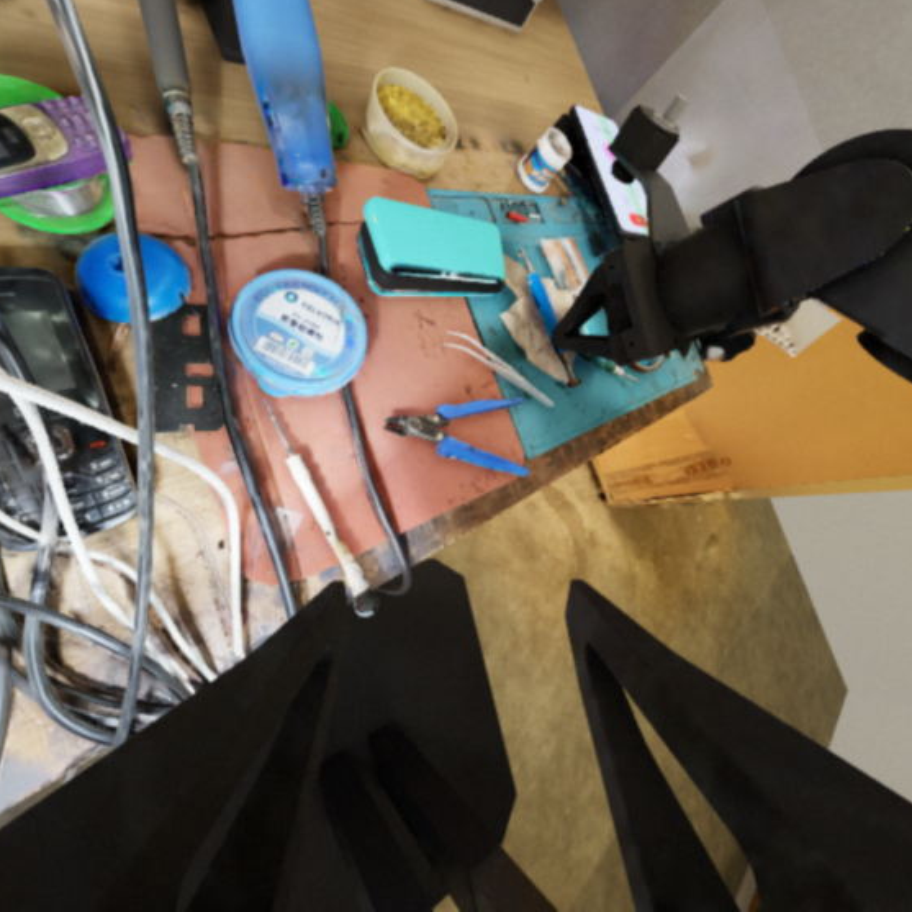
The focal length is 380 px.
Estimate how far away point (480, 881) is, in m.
0.419
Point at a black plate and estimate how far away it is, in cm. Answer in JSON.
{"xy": [167, 401], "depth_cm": 18.9}
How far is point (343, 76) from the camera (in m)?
0.293
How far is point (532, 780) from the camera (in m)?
1.150
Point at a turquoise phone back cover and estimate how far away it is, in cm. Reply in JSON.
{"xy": [406, 241], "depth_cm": 24.6}
